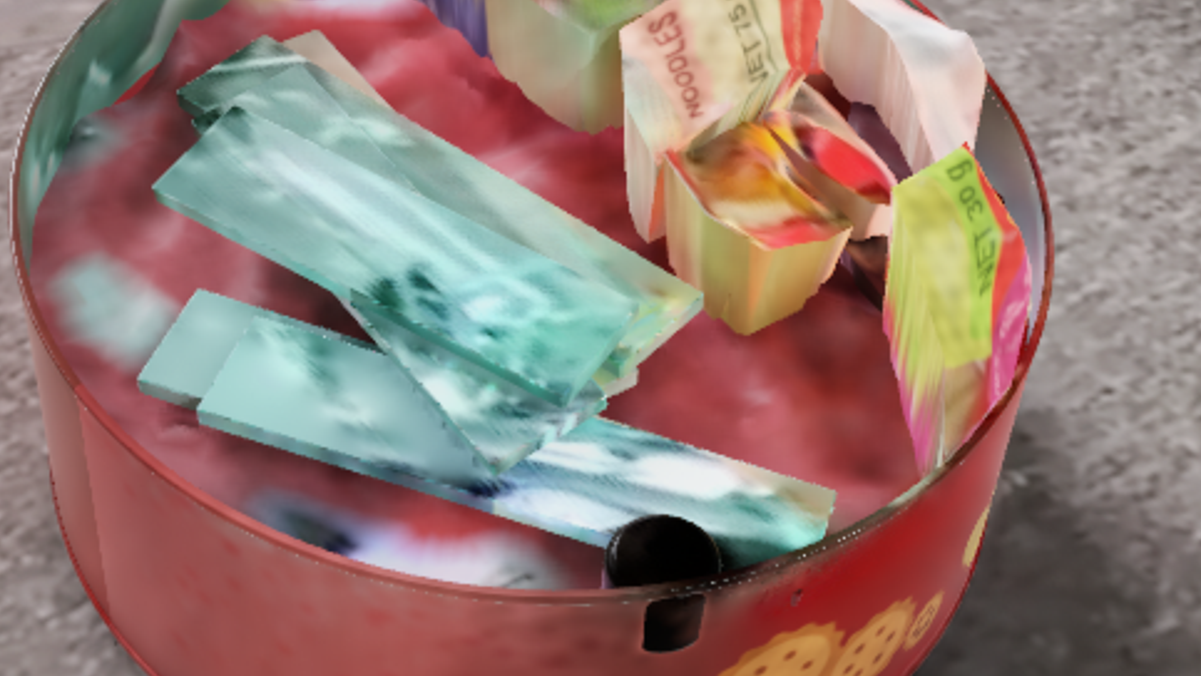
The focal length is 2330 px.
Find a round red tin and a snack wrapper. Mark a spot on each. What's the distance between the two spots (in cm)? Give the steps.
Round red tin: pixel (578, 674), depth ≈ 48.3 cm
Snack wrapper: pixel (941, 217), depth ≈ 48.1 cm
Difference in the image plane ≈ 12.1 cm
Depth difference = 48.3 - 48.1 = 0.2 cm
Straight-line distance = √(difference in the image plane² + depth difference²) = √(12.1² + 0.2²) = 12.1 cm
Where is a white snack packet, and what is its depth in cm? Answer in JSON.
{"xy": [883, 65], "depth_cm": 57.0}
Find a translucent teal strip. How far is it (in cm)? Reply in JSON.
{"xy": [615, 463], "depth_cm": 50.0}
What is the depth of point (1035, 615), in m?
0.581
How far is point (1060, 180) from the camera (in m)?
0.679
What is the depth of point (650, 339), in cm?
51.6
